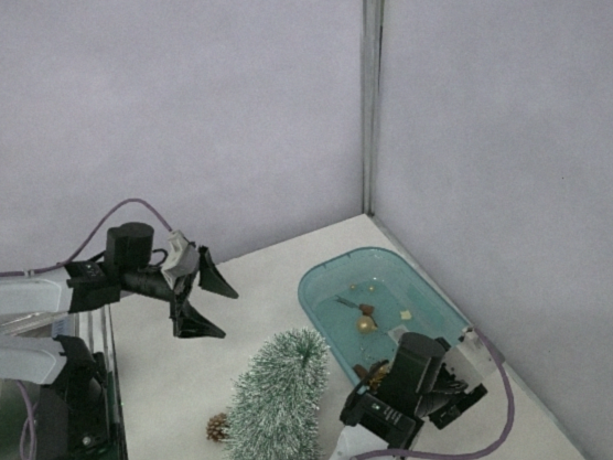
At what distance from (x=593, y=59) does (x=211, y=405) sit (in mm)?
803

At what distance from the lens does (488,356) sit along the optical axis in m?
0.574

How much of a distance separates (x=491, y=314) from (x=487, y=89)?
0.436 meters

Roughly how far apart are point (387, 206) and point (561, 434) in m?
0.615

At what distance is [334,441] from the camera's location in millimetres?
730

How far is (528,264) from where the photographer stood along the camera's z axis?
0.715m

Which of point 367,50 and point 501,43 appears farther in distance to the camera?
point 367,50

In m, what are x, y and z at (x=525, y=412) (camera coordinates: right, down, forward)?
(0.389, 0.325, 0.753)

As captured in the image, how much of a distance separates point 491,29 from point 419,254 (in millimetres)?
540

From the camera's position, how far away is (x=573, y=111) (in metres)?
0.561

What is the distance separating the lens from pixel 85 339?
924 mm

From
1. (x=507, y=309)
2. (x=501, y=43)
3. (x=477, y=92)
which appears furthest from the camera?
(x=507, y=309)

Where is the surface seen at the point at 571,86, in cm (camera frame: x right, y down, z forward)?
(33.8, -18.3, 55.3)

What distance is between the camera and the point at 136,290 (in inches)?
27.76

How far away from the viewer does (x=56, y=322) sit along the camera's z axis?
0.960 meters

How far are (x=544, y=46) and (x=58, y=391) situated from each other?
0.945 meters

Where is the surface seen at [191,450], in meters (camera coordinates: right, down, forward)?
(-0.206, 0.394, 0.731)

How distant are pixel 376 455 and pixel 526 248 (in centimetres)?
44.6

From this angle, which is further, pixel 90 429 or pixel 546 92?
pixel 90 429

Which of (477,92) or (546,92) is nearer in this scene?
(546,92)

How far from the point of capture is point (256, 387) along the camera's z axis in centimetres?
45.1

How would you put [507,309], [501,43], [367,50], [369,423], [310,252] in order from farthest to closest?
[310,252]
[367,50]
[507,309]
[501,43]
[369,423]

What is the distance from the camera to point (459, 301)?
945 mm
